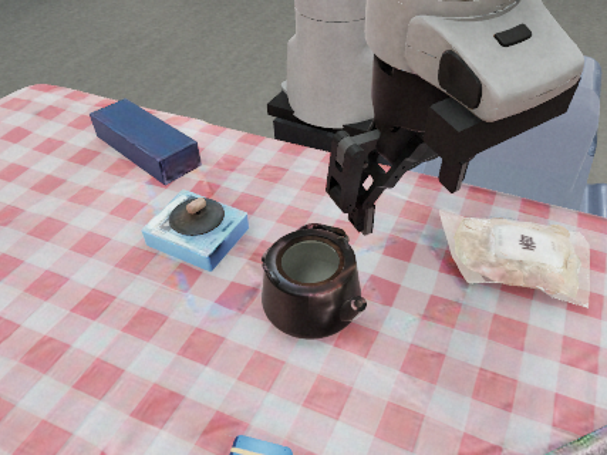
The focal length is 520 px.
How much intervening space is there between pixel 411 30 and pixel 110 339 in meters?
0.379

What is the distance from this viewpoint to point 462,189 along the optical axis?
2.031 ft

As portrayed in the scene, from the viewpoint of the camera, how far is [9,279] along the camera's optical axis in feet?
1.786

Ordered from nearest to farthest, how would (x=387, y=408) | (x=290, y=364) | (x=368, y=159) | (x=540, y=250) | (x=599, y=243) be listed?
(x=368, y=159) → (x=387, y=408) → (x=290, y=364) → (x=540, y=250) → (x=599, y=243)

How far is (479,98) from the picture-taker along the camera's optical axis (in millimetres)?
260

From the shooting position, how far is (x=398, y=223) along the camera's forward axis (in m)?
0.581

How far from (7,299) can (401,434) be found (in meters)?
0.400

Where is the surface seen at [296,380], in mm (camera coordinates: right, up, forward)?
(-6, -132, 446)

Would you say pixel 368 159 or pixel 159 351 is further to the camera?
pixel 159 351

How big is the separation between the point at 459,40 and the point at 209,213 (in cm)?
35.5

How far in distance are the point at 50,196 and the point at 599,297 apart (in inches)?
24.48

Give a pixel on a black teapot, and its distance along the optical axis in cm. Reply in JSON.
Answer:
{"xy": [309, 300], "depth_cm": 43.8}

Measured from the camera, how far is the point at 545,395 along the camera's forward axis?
1.392ft

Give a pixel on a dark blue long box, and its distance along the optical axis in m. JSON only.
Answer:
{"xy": [165, 175], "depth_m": 0.638}

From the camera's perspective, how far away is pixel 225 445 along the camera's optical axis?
16.06 inches

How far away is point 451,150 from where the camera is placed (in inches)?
10.92

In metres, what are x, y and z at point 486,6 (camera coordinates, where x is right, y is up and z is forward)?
(0.094, 0.114, 0.262)

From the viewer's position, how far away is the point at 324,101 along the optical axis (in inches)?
27.27

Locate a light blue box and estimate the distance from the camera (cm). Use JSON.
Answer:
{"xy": [231, 226], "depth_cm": 55.3}

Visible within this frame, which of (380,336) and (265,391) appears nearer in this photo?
(265,391)
